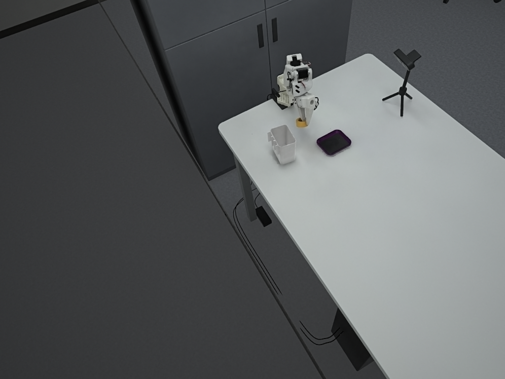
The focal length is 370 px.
Can I get the width of the shallow rectangular container at x=340, y=140 in feet?

About 0.3ft.

How far away from the viewer does the shallow rectangular container at x=340, y=140 sit in feet?

About 4.4ft.

Let me know the depth of the white container at x=283, y=145. Answer in feet.

About 4.5ft.

Length of the straight line joining the white container at x=283, y=145 and the shallow rectangular container at x=340, y=140 in feet?

About 0.7ft.

